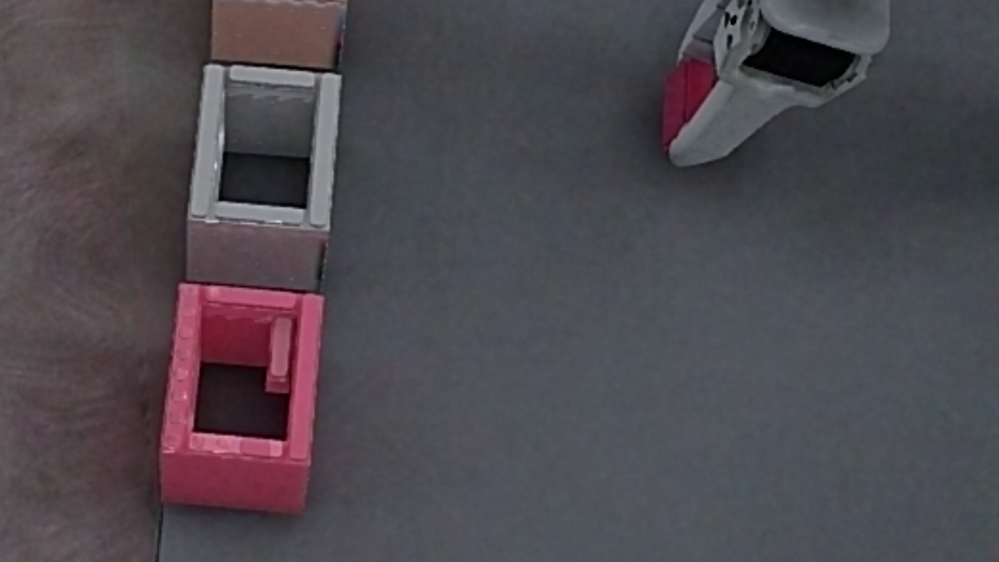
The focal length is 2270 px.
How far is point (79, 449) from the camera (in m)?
0.791
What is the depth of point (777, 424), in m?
0.798
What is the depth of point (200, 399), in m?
0.796
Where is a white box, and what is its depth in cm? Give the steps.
Position in the image: (246, 116)
Edge pixels: (253, 285), (271, 69)
Size in pixels = sqrt((271 - 253)^2 + (285 - 69)^2) = 217 px
Physical size ≈ 7.7 cm
Distance from the camera = focal length * physical size / size in pixels = 2270 * 7.7 / 217 = 80.5 cm
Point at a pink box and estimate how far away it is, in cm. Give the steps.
Position in the image: (286, 321)
Edge pixels: (230, 507), (248, 288)
Size in pixels = sqrt((248 - 230)^2 + (507 - 288)^2) = 220 px
Physical size ≈ 7.6 cm
Distance from the camera = focal length * physical size / size in pixels = 2270 * 7.6 / 220 = 78.4 cm
